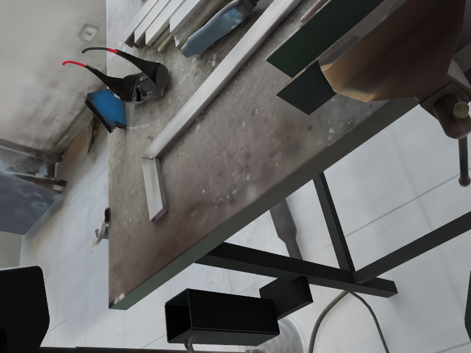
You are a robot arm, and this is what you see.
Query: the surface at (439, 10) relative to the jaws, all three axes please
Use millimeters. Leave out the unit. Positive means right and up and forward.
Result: 128, 85, 281
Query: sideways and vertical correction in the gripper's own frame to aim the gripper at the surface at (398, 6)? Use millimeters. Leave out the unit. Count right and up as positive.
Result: 96, 88
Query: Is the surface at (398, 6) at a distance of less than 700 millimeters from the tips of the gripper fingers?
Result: Yes.
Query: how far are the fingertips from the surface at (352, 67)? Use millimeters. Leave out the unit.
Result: 317
